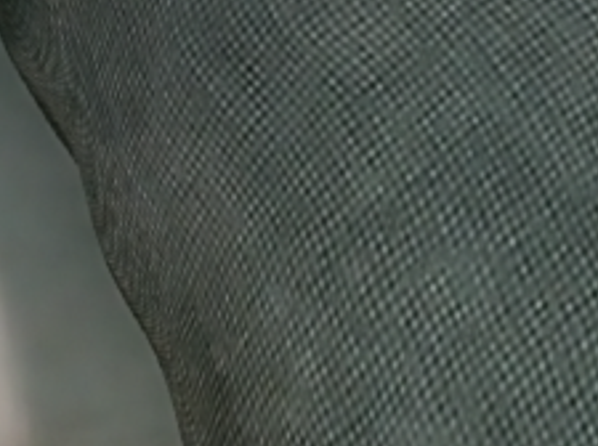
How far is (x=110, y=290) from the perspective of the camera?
0.789 ft

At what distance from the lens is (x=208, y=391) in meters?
0.086

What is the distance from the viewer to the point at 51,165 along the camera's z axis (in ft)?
0.812

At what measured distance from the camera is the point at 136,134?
9.3 cm

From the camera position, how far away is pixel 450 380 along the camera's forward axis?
0.240ft

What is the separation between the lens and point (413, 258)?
0.076m

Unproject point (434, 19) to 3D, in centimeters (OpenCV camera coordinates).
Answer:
(1.6, -2.5, 8.4)

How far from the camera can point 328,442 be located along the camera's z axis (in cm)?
7.4

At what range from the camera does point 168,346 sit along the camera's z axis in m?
0.097

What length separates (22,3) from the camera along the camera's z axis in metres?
0.118

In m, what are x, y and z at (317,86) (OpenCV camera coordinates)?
(0.002, -0.016, 0.083)

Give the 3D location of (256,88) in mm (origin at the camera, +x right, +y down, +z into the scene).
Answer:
(-5, -17, 85)

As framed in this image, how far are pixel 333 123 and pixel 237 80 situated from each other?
0.046 ft
